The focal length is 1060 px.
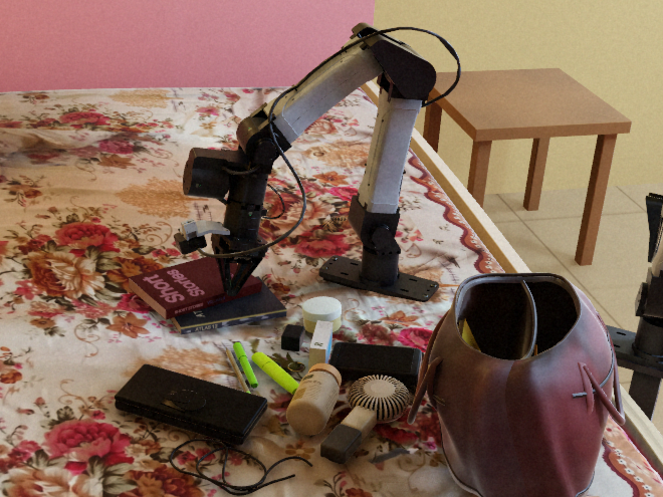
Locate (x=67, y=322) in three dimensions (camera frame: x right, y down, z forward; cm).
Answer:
(-40.8, 11.5, 163.6)

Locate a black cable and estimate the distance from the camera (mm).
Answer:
(265, 473), 1348 mm

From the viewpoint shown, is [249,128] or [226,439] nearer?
[226,439]

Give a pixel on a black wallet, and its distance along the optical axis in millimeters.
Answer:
(201, 399), 1436 millimeters

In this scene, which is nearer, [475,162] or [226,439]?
[226,439]

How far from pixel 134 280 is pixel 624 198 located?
6.088 feet

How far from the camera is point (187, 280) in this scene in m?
1.730

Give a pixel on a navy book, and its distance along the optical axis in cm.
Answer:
[256,303], 172.1 cm

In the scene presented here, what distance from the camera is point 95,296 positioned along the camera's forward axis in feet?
5.653

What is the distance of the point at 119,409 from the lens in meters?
1.439

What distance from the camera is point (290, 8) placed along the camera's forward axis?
2.609 meters

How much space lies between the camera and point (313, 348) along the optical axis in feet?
5.030

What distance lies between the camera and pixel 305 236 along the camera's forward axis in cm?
198.4

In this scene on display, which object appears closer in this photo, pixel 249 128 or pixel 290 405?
pixel 290 405

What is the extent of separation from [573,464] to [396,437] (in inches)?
10.40

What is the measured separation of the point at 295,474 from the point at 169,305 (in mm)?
411

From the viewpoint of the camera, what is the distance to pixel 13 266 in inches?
69.15

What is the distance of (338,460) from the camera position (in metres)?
1.377

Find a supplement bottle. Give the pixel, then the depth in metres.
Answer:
(313, 419), 1.413 metres

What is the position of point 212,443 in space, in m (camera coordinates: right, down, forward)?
(-0.158, 0.259, 1.408)

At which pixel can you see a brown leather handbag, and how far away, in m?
[504, 403], 1.208 m

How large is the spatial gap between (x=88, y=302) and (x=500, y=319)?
25.91 inches

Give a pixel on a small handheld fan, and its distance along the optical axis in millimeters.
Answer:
(379, 407), 1457 millimeters
